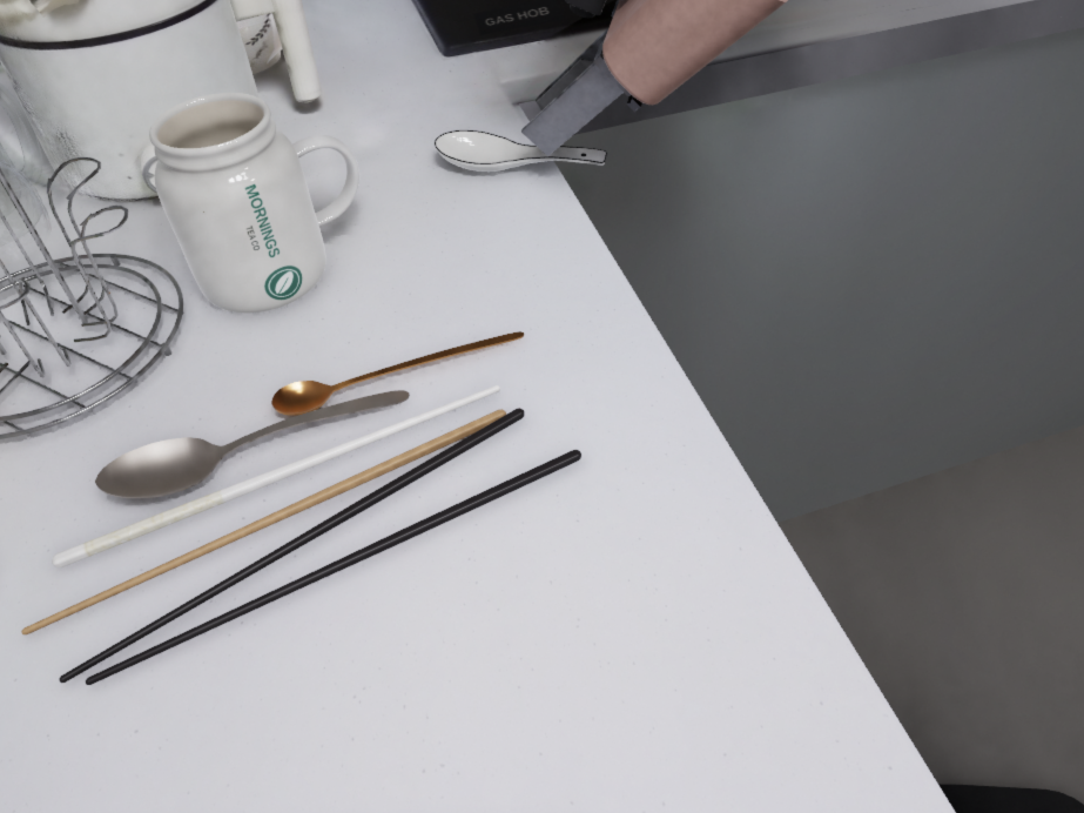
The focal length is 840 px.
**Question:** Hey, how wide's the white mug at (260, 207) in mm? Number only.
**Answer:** 115

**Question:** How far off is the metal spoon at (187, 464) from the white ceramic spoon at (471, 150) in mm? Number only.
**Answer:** 318

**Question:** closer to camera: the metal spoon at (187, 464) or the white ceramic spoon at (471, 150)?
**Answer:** metal spoon

